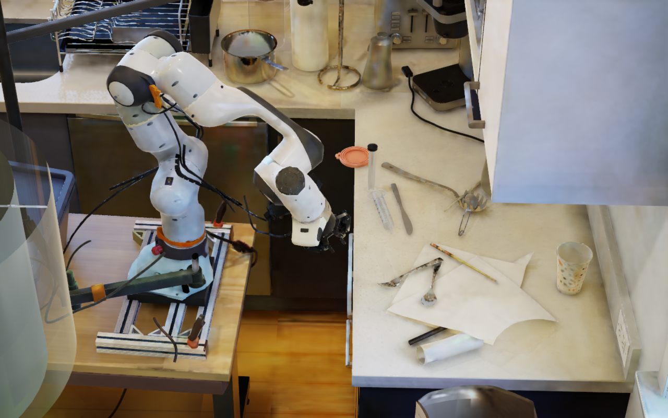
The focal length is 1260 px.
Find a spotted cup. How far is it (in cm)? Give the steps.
Location: (576, 270)
Endpoints: (574, 241), (574, 294)
Apparent span = 294 - 241 = 53 px
True span ≈ 13.1 cm
Distance from the camera = focal length * true span / apparent span = 1260 * 13.1 / 53 = 311.4 cm
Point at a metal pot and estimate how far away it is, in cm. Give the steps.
Location: (244, 53)
Endpoints: (224, 67), (277, 44)
Apparent span = sqrt((277 - 224)^2 + (67 - 44)^2) = 58 px
True span ≈ 17.7 cm
Distance from the camera = focal length * true span / apparent span = 1260 * 17.7 / 58 = 384.5 cm
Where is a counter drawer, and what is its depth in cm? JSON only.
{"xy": [350, 315], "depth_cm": 318.2}
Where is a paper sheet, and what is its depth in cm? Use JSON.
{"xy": [465, 295], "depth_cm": 308.4}
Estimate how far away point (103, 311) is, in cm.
333.1
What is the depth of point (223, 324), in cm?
330.0
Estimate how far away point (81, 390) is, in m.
4.124
